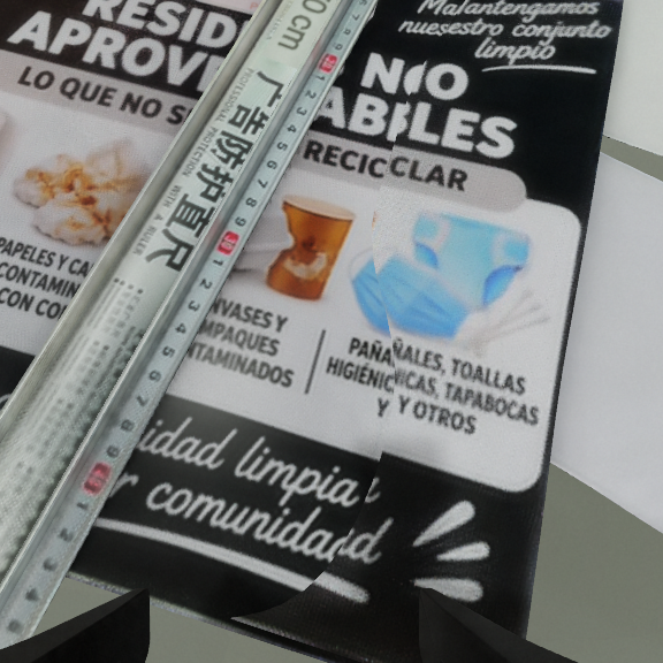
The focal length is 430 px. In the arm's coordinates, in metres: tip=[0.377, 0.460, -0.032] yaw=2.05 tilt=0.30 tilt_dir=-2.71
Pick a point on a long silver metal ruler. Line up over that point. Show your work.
Long silver metal ruler: pixel (88, 368)
Going straight down, the gripper lands at: (288, 556)
Gap right in the picture ≈ -0.077 m
Gap up in the picture ≈ 0.065 m
Picture right, in the arm's axes = (cos(yaw), sin(yaw)) = (cos(2.05), sin(2.05)) = (-0.461, 0.887)
Picture up, in the arm's axes = (-sin(yaw), cos(yaw)) = (-0.887, -0.461)
Move = gap right · picture right + gap up · picture up = -0.077 · (-0.461, 0.887) + 0.065 · (-0.887, -0.461) = (-0.022, -0.098) m
Target = tip + move = (0.377, 0.460) + (-0.022, -0.098) = (0.355, 0.362) m
Distance to move = √((-0.022)² + (-0.098)²) = 0.100 m
Lined up before moving (within 0.02 m)? 0.100 ≥ 0.02, so no
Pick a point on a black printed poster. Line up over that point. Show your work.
Black printed poster: pixel (492, 246)
Going straight down, the gripper lands at: (288, 556)
Gap right in the picture ≈ 0.082 m
Gap up in the picture ≈ 0.117 m
Picture right, in the arm's axes = (cos(yaw), sin(yaw)) = (cos(2.05), sin(2.05)) = (-0.461, 0.887)
Picture up, in the arm's axes = (-sin(yaw), cos(yaw)) = (-0.887, -0.461)
Move = gap right · picture right + gap up · picture up = 0.082 · (-0.461, 0.887) + 0.117 · (-0.887, -0.461) = (-0.142, 0.019) m
Target = tip + move = (0.377, 0.460) + (-0.142, 0.019) = (0.235, 0.479) m
Distance to move = √((-0.142)² + 0.019²) = 0.143 m
Lined up before moving (within 0.02 m)? 0.143 ≥ 0.02, so no
